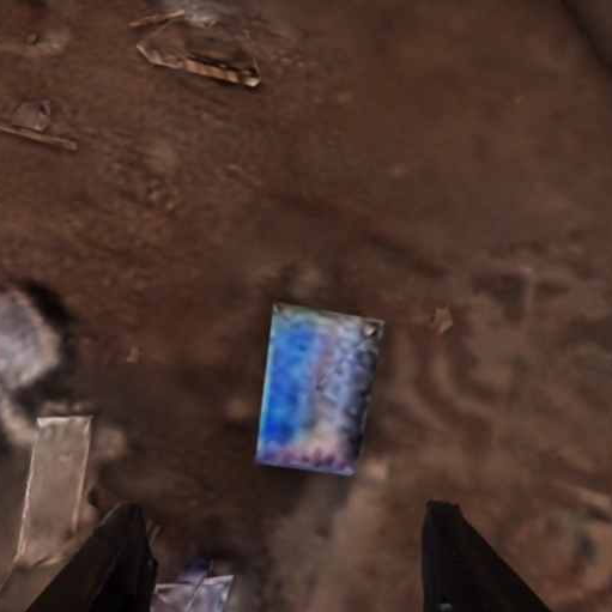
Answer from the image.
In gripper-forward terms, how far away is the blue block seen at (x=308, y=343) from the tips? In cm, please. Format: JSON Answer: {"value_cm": 4.2}
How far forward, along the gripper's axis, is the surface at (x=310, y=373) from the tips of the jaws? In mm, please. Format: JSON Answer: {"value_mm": 36}
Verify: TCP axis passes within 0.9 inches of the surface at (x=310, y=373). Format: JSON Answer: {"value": true}
